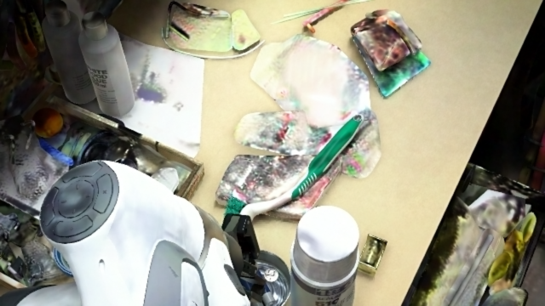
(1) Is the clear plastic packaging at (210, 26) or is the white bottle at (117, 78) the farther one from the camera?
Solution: the clear plastic packaging
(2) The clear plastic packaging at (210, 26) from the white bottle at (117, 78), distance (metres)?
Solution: 0.214 m
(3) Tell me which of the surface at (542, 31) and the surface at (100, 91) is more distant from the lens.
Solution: the surface at (542, 31)
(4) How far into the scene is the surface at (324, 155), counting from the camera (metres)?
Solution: 0.982 m
